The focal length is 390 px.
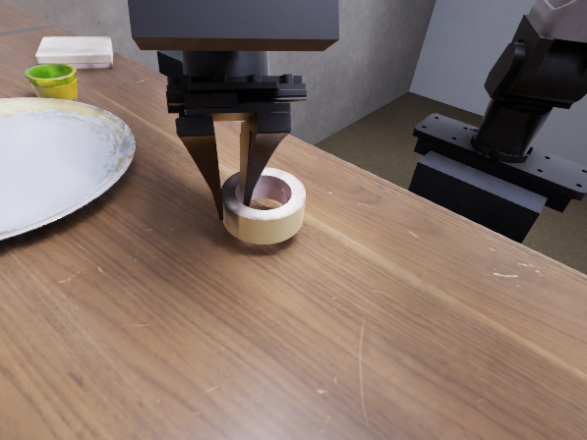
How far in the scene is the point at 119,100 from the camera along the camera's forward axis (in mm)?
523

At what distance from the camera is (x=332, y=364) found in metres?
0.26

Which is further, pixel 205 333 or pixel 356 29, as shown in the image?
pixel 356 29

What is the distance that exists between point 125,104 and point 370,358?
44.4cm

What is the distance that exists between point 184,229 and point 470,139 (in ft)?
1.18

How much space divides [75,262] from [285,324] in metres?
0.17

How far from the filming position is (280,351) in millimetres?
262

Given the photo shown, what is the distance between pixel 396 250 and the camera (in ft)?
1.14

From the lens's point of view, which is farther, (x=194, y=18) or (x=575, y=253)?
(x=575, y=253)

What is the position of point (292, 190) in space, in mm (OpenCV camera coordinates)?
(-1, -25, 328)

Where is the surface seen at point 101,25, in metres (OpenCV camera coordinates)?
(-0.506, -0.515, 1.032)

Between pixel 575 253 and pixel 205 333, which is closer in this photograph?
pixel 205 333

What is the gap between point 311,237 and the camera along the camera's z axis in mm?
350

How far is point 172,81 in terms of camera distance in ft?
0.74

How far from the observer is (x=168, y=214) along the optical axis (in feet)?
1.17

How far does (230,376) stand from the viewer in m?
0.25

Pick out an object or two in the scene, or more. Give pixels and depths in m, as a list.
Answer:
- tape roll [240,220]: 0.303 m
- green cup [63,78]: 0.472 m

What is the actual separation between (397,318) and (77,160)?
348 mm
